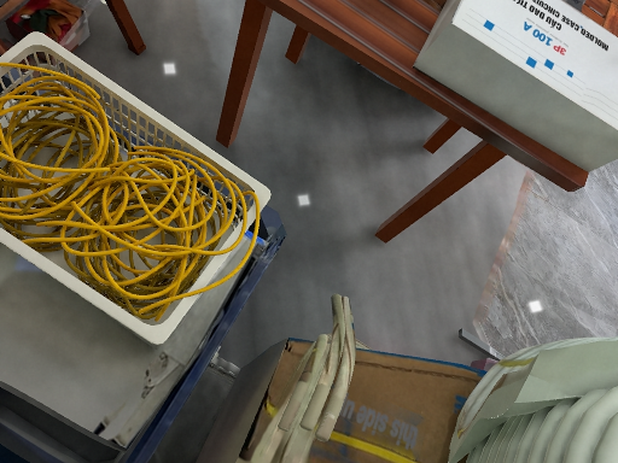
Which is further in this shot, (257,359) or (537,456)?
(257,359)

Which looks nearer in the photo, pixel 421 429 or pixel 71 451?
pixel 421 429

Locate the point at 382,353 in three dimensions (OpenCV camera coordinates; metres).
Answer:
(0.105, 0.177, 0.727)

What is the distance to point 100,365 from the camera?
747 millimetres

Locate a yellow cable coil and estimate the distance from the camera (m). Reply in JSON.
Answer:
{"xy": [181, 253], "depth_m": 0.626}

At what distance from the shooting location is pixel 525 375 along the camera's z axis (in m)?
0.507

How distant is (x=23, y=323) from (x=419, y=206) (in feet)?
2.387

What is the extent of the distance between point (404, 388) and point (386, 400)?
0.036 metres

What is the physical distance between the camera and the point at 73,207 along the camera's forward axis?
64.9cm

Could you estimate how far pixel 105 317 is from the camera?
75.7 cm

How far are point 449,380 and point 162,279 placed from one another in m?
0.444

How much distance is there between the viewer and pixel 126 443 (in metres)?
0.731

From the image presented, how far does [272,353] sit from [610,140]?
1.807 feet

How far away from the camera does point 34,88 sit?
0.691 meters

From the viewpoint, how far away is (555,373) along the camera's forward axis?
49.3 centimetres

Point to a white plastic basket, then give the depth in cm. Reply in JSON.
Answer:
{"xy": [52, 48], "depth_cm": 67.3}

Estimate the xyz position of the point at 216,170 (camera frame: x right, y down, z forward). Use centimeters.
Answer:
(-12.4, -8.2, 67.9)

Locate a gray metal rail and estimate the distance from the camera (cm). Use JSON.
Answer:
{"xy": [467, 337], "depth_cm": 117.0}

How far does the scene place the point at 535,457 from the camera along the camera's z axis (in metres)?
0.471

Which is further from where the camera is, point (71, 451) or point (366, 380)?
point (71, 451)
